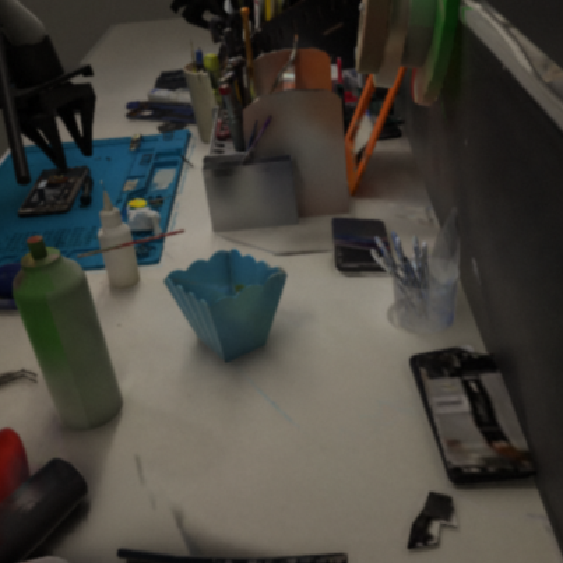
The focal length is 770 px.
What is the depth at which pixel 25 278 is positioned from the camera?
596mm

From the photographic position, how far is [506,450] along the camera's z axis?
576mm

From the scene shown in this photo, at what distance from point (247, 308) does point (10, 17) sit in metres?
0.402

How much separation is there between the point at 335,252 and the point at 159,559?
0.447 metres

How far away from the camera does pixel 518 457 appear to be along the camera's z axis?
1.865 feet

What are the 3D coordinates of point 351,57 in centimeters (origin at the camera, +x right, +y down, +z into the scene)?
(13.4, -42.9, 147.3)

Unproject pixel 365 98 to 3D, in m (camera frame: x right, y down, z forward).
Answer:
(0.121, -0.263, 1.102)

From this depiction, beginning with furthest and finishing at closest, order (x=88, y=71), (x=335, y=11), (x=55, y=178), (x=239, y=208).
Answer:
(x=335, y=11), (x=55, y=178), (x=239, y=208), (x=88, y=71)

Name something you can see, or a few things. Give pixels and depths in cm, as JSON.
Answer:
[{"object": "black hose", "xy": [18, 154], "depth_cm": 65.4}, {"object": "flat black scrap", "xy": [429, 527], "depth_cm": 53.4}]

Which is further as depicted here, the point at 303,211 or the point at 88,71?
the point at 303,211

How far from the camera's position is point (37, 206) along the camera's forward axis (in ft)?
3.523

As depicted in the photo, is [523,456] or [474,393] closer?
[523,456]

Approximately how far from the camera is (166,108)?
4.694 feet

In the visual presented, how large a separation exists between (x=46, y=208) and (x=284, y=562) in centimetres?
71.3

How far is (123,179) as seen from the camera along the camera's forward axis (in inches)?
44.86

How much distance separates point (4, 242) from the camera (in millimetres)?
1001

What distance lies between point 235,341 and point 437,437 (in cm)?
21.5

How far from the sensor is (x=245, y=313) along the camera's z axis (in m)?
0.711
